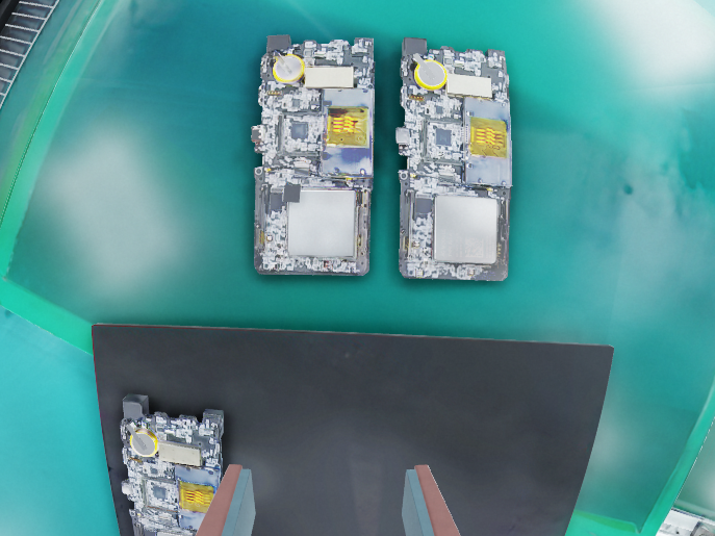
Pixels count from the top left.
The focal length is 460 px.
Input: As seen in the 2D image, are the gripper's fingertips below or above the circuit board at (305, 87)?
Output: below
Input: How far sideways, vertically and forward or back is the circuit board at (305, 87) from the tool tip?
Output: left by 1.5cm, up by 16.3cm, forward by 16.7cm
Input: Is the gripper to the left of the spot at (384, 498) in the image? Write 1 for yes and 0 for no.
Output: 1
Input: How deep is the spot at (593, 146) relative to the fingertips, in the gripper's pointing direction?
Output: around 16.9cm
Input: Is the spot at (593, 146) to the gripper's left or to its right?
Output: right
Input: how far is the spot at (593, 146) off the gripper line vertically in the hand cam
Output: up by 13.9cm
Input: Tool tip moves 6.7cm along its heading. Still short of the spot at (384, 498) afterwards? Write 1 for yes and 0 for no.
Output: 1
